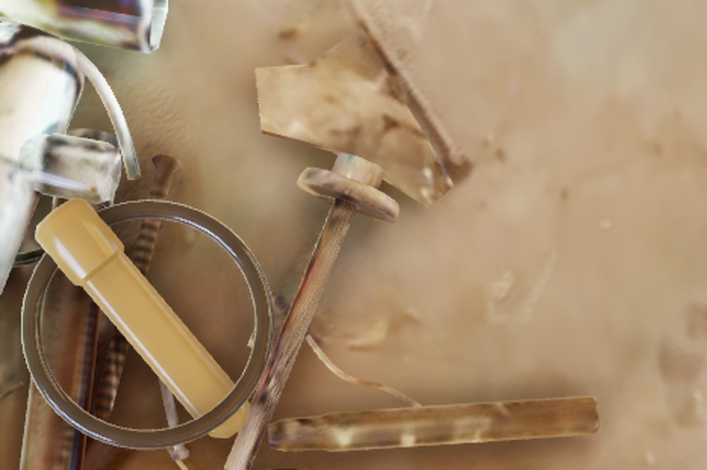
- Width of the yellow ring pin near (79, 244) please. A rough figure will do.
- 0.05 metres
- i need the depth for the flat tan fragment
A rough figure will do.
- 0.46 metres
